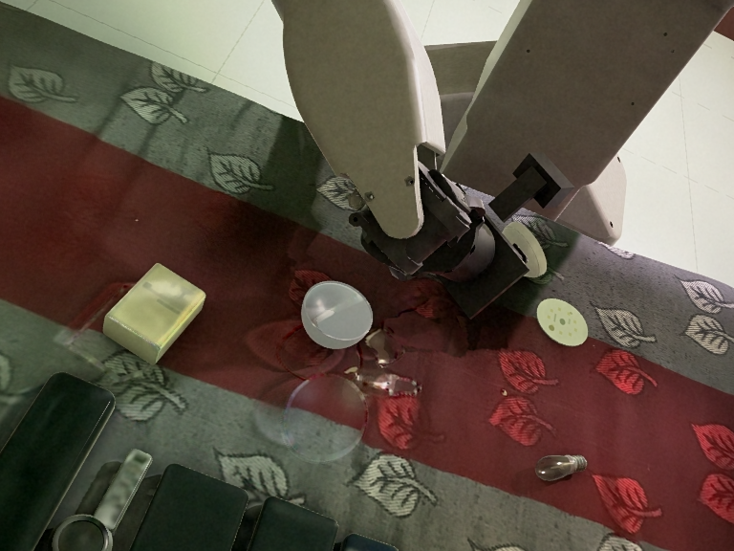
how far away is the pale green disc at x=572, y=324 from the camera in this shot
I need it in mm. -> Estimated at 805 millimeters.
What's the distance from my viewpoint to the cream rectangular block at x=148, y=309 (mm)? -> I'd estimate 619 millimeters.
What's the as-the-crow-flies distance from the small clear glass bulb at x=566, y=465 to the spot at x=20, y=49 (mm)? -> Roughly 625 millimeters in a straight line.
